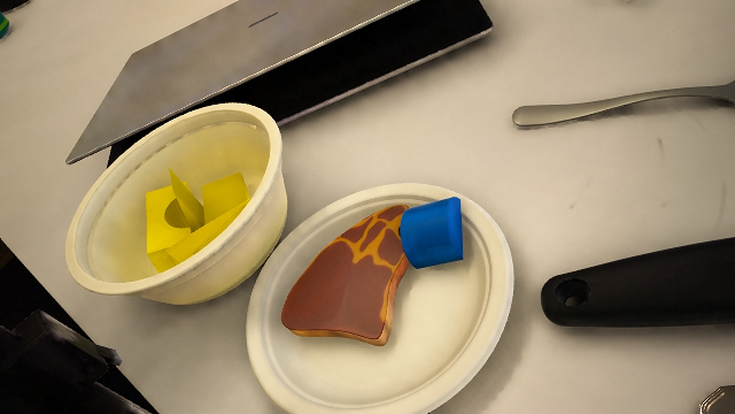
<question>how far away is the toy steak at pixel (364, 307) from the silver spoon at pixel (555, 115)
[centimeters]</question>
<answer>16.7 centimeters.</answer>
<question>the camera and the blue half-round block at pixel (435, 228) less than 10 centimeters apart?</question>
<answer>No.</answer>
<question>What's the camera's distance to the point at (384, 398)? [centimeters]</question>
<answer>27.7 centimeters.</answer>
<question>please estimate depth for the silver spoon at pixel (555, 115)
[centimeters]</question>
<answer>36.0 centimeters.</answer>
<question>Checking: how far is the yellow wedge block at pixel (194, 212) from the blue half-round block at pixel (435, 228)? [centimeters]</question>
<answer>16.6 centimeters.</answer>
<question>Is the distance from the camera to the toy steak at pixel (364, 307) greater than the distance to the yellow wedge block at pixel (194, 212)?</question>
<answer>No.</answer>
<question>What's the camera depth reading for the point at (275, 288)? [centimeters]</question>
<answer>34.6 centimeters.</answer>
